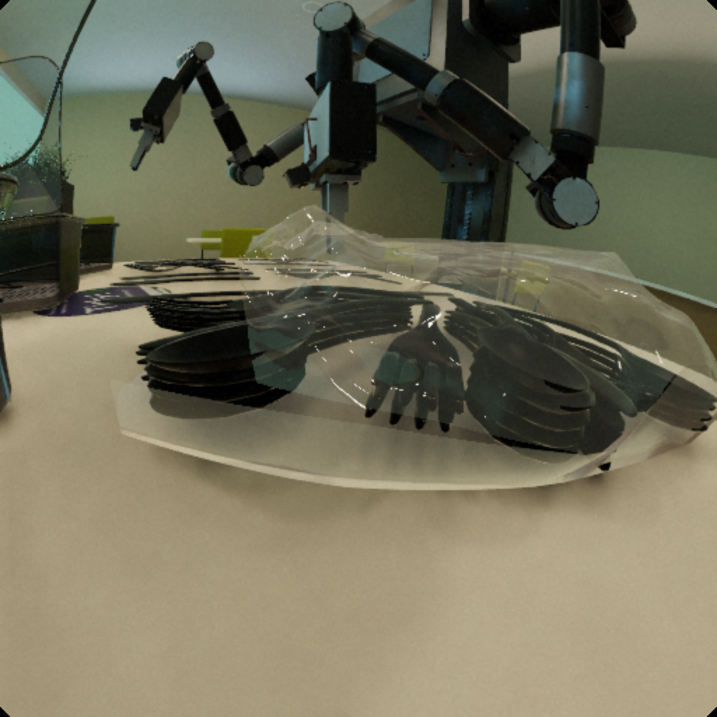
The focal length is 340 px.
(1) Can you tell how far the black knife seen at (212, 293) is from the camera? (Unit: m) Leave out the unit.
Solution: 0.241
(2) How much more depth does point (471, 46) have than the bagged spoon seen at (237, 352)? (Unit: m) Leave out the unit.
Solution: 0.319
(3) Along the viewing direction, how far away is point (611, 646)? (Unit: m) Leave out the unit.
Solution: 0.030
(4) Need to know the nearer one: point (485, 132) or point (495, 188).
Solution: point (485, 132)
